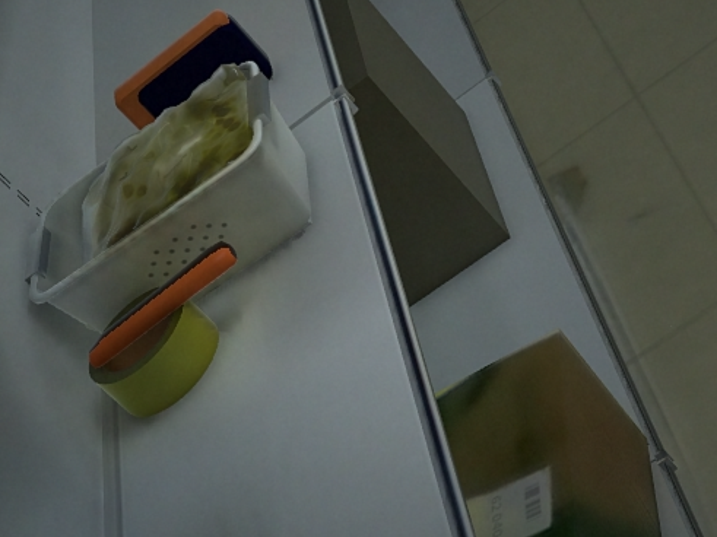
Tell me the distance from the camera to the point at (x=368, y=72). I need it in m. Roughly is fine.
2.2 metres
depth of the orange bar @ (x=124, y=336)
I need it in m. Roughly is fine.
1.4 metres
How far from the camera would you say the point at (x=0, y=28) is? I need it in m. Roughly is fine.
1.9 metres
